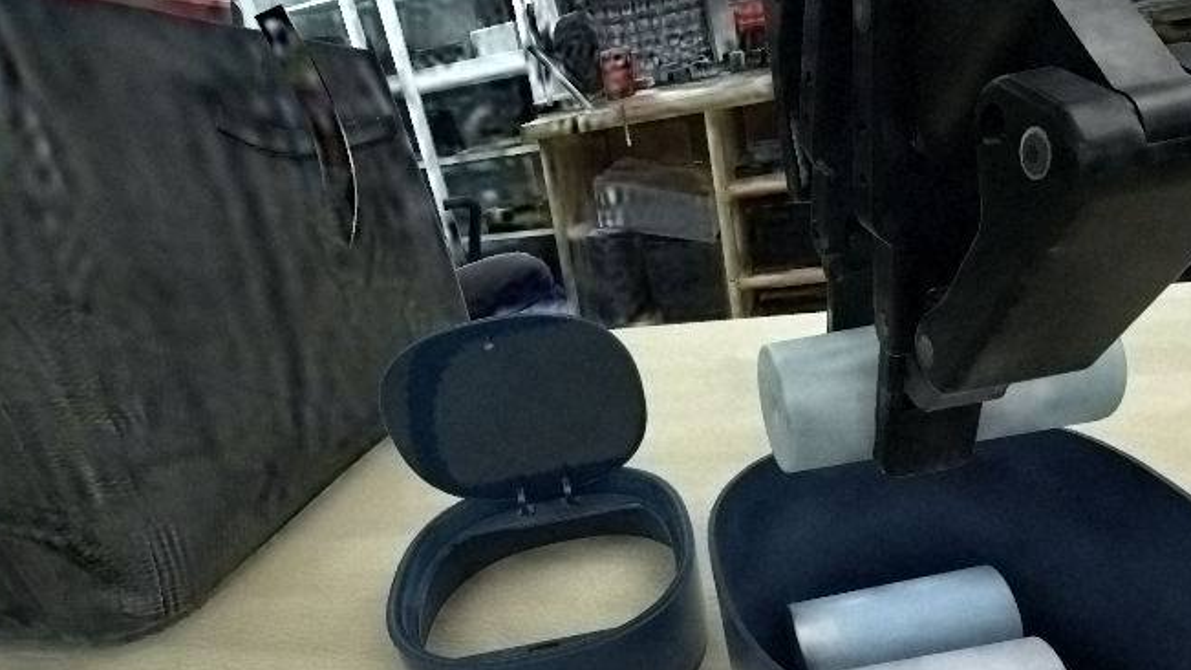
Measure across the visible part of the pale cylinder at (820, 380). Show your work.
Physical span ~ 3.2 cm
Edges: (813, 335), (835, 464)
Span in the image = sqrt((835 - 813)**2 + (464 - 335)**2) = 131 px
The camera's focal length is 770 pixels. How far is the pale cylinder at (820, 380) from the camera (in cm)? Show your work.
Distance from the camera = focal length * physical span / span in the image = 770 * 3.2 / 131 = 18.8 cm
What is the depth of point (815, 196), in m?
0.182
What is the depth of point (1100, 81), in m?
0.093
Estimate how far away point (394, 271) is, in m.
0.577
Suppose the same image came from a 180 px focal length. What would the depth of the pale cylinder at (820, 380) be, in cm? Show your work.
Distance from the camera = focal length * physical span / span in the image = 180 * 3.2 / 131 = 4.4 cm
